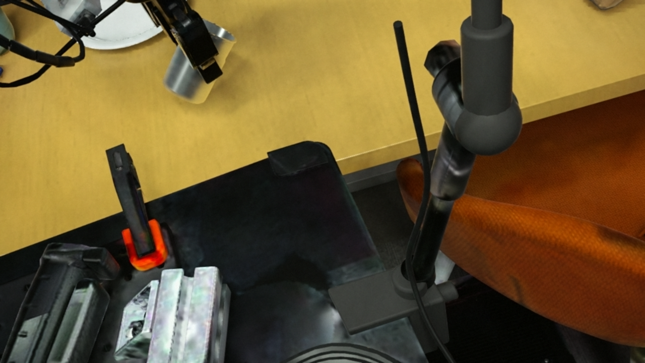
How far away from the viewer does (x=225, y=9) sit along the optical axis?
1.022 metres

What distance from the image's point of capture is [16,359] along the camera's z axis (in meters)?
0.489

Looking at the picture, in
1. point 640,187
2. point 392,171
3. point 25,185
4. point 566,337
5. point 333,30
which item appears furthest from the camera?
point 392,171

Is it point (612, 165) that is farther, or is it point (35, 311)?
point (612, 165)

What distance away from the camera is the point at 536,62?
0.871 metres

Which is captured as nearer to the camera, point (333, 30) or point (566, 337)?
point (333, 30)

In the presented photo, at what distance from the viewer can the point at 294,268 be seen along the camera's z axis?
0.562 m

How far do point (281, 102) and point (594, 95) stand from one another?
14.02 inches

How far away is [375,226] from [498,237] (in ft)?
2.591

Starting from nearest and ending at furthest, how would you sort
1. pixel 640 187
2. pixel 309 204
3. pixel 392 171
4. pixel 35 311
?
pixel 35 311, pixel 309 204, pixel 640 187, pixel 392 171

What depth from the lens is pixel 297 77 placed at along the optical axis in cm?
92.0

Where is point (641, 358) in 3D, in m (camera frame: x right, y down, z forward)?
(0.477, 0.264, 1.134)

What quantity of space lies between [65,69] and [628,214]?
0.801 metres

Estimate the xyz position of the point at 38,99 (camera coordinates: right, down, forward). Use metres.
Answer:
(-0.366, -0.106, 0.975)

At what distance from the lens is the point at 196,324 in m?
0.486

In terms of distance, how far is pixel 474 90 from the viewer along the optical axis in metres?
0.371

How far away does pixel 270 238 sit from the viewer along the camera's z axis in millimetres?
582

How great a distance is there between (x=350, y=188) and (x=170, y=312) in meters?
1.243

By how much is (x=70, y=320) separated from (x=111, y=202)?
360 mm

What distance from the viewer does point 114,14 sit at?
3.450ft

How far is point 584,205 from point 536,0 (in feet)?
1.065

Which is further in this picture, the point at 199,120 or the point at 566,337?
the point at 566,337

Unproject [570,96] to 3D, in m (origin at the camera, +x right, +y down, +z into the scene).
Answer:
(0.274, -0.094, 0.837)
